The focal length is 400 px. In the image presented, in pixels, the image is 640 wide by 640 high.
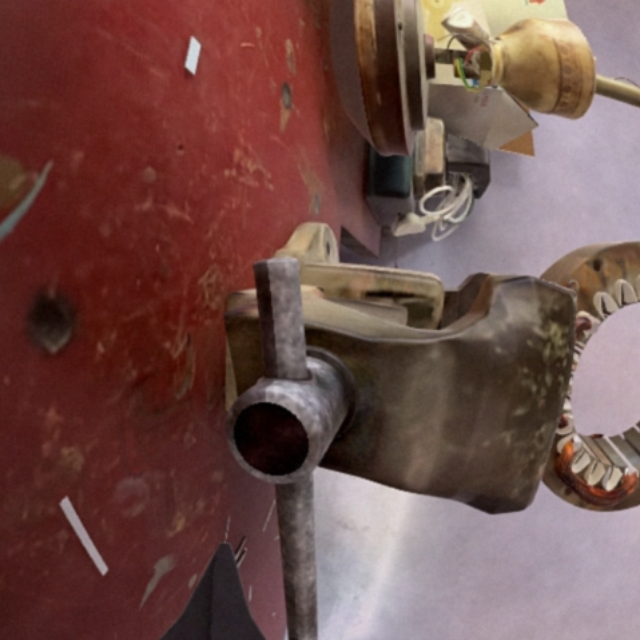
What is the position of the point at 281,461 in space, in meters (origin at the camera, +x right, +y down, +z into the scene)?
(-0.010, 0.037, 0.101)

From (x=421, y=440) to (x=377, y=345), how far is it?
36 mm

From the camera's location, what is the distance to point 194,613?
6.5cm

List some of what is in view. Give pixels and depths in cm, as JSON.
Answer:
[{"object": "electrical appliance", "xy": [477, 161], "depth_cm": 52.6}, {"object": "bench vise", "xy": [333, 338], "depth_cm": 13.2}]

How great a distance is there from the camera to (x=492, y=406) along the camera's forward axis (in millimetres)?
126

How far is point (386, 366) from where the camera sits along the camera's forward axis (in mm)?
127

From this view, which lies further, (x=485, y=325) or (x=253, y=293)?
(x=253, y=293)

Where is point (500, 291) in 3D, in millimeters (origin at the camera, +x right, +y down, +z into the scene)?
(66, -12, 140)

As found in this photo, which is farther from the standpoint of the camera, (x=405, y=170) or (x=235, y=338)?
(x=405, y=170)

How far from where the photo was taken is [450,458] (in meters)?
0.131

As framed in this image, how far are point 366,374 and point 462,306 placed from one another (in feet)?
0.467

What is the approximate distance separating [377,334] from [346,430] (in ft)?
0.112

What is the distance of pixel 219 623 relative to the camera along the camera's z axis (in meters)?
0.060

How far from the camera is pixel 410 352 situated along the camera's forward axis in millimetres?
126

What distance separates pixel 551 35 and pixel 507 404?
0.367 m

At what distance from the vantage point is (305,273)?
0.811 ft

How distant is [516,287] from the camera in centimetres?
13.8

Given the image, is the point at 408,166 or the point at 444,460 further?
the point at 408,166
